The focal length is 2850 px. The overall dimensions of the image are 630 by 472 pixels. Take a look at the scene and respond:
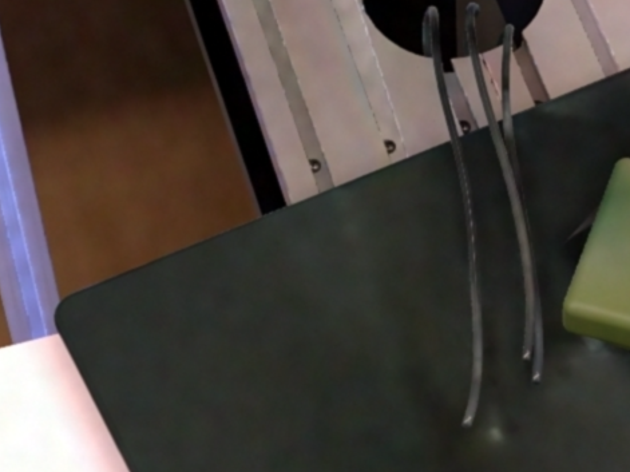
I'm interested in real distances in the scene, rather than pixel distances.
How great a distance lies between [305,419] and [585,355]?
0.453ft

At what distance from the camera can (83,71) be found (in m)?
2.469

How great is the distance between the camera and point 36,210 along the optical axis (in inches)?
77.29

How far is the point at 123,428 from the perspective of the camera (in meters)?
1.356

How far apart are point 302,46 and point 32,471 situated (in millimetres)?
283

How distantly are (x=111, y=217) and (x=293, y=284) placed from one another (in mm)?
985

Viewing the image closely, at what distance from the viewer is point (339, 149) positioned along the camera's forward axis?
57.62 inches

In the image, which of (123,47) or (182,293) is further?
(123,47)

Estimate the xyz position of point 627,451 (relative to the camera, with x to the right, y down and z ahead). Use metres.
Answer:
(0.147, 0.101, 1.332)

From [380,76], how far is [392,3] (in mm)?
459

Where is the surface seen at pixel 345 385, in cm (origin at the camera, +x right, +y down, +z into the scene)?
(1.5, 7.2, 136.3)

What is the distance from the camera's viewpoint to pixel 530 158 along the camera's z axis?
4.722ft

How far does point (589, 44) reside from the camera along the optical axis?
1.496 m

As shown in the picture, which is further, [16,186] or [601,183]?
[16,186]

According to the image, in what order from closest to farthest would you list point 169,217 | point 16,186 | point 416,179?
1. point 416,179
2. point 16,186
3. point 169,217

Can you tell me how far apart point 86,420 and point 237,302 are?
0.094m

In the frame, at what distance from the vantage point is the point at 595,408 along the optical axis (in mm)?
1348

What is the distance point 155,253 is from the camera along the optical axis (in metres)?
2.347

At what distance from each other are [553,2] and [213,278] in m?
0.254

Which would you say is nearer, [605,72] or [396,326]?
[396,326]

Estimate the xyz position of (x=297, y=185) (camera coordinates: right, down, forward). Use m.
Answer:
(-0.009, -0.026, 1.451)

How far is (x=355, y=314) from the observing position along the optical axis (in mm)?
1388

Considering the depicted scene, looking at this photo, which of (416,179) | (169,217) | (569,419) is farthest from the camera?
(169,217)
